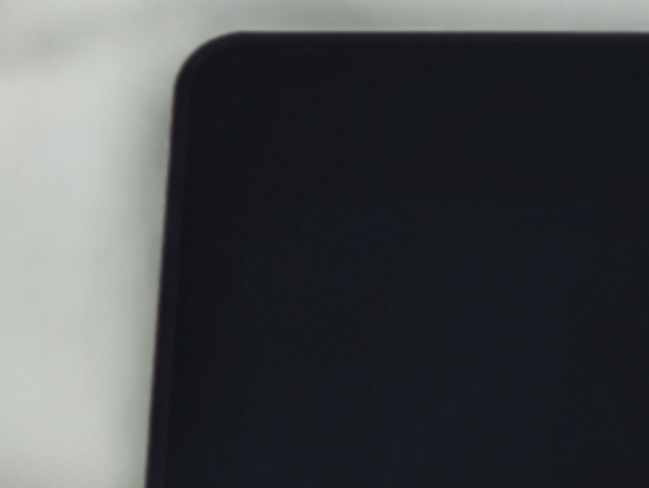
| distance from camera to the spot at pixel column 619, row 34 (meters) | 0.220 |
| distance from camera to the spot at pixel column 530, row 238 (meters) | 0.208 |
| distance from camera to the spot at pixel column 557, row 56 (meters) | 0.219 |
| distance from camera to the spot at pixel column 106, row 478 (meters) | 0.209 |
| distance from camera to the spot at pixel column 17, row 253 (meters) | 0.223 |
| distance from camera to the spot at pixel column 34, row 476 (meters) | 0.210 |
